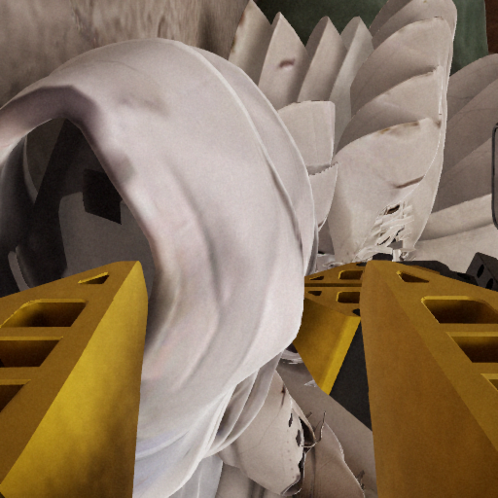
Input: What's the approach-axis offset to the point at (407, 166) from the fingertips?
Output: 264 mm.
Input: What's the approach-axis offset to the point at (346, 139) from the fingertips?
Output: 336 mm.
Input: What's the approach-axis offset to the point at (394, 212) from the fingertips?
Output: 298 mm.
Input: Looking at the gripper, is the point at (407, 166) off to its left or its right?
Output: Right.
